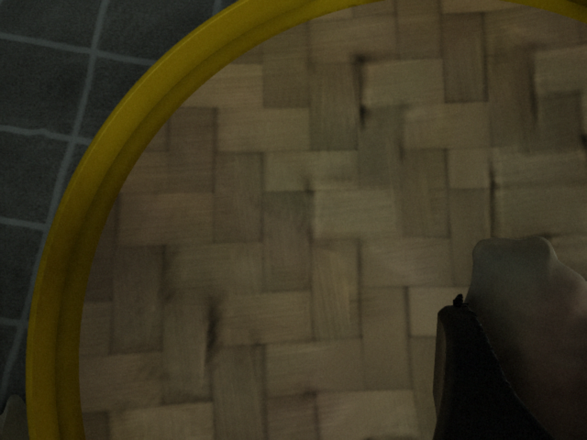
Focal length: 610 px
Question: Could you work out the distance between pixel <203, 332> and pixel <306, 183> (centimeters)? Answer in JSON.
Answer: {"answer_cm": 5}

Question: Distance of pixel <457, 344> from the lens (centimeters)? Answer in JSON.
Answer: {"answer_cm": 10}

Question: Find the depth of pixel <203, 332>. In centimeters, please. Answer in JSON.
Answer: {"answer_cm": 17}

Question: What's the range from the camera to pixel <296, 363> (centimeters)? Answer in JSON.
Answer: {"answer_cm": 17}

Question: Pixel <533, 318> or pixel <306, 183>, farther from camera? Answer in JSON.
Answer: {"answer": "pixel <306, 183>"}

Question: distance camera pixel <360, 175>
In centimeters, please. Answer in JSON.
Answer: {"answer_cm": 19}

